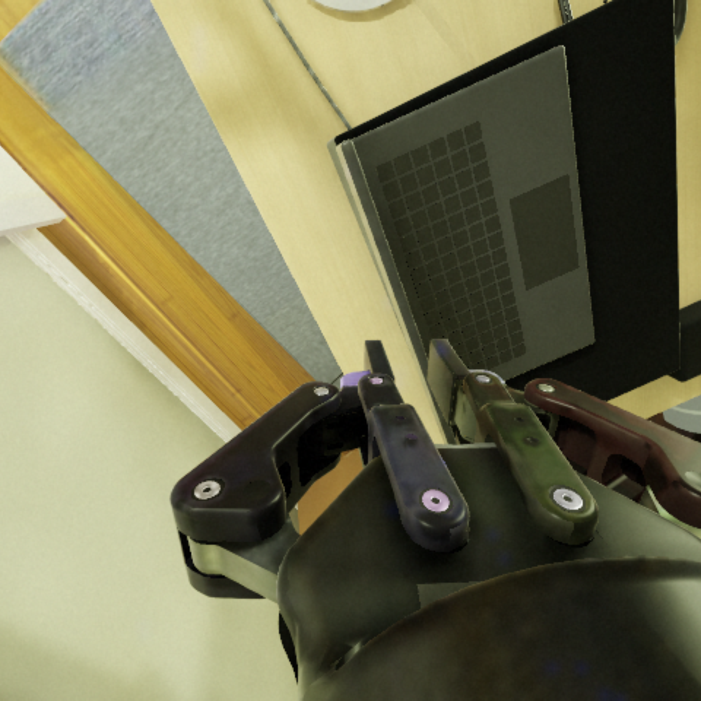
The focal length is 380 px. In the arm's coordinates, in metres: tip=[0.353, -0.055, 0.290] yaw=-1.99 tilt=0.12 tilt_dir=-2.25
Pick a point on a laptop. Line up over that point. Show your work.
Laptop: pixel (514, 270)
Going straight down, the gripper lands at: (323, 236)
Gap right in the picture ≈ 0.213 m
Gap up in the picture ≈ -0.028 m
Picture right, in the arm's axes = (cos(yaw), sin(yaw)) = (cos(-1.99), sin(-1.99)) = (-0.407, -0.913)
Picture up, in the arm's axes = (-sin(yaw), cos(yaw)) = (0.913, -0.407)
Move = gap right · picture right + gap up · picture up = 0.213 · (-0.407, -0.913) + (-0.028) · (0.913, -0.407) = (-0.112, -0.183) m
Target = tip + move = (0.353, -0.055) + (-0.112, -0.183) = (0.241, -0.238) m
Distance to move = √((-0.112)² + (-0.183)²) = 0.215 m
Lined up already (within 0.02 m)? 0.215 ≥ 0.02, so no
